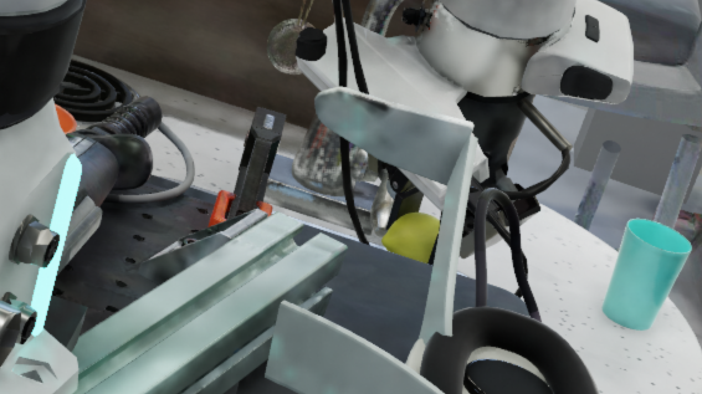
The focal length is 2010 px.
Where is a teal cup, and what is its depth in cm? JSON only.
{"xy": [657, 270], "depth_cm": 138.7}
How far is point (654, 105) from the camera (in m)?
2.209
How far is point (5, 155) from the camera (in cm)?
64.5
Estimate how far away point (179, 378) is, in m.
0.785
